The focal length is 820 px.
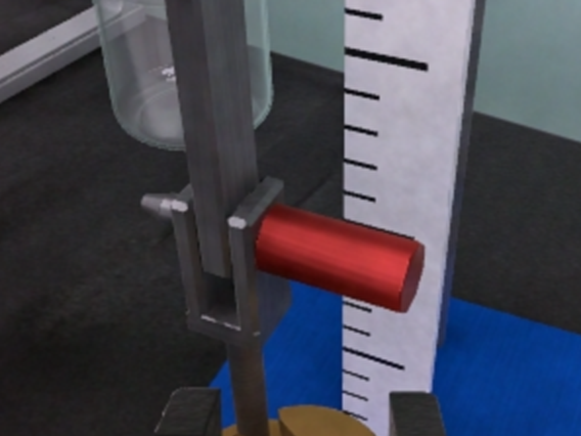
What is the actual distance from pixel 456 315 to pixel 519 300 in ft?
0.129

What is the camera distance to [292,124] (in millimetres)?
444

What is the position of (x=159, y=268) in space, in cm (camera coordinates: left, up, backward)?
(5.6, -2.2, -35.6)

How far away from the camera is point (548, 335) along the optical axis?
29.9cm

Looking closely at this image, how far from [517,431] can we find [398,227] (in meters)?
0.101

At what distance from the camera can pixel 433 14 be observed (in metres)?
0.170

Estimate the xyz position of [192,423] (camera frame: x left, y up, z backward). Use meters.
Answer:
(0.015, -0.031, -0.123)

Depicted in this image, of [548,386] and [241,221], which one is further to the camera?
[548,386]

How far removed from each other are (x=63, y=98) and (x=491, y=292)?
10.67 inches

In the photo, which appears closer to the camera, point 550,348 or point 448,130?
point 448,130

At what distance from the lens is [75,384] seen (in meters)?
0.308

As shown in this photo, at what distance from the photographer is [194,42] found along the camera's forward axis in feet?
0.317

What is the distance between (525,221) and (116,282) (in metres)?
0.185

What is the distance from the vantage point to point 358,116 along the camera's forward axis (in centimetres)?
19.4

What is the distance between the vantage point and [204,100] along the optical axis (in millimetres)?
101

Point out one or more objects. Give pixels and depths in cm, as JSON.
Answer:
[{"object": "slotted mass", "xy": [341, 433], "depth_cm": 14.0}, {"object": "pin", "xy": [360, 255], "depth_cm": 10.9}, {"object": "stem", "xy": [259, 309], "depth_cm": 12.2}]

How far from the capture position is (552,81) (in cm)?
69.9

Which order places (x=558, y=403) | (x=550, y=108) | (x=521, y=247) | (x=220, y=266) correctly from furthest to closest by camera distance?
(x=550, y=108)
(x=521, y=247)
(x=558, y=403)
(x=220, y=266)
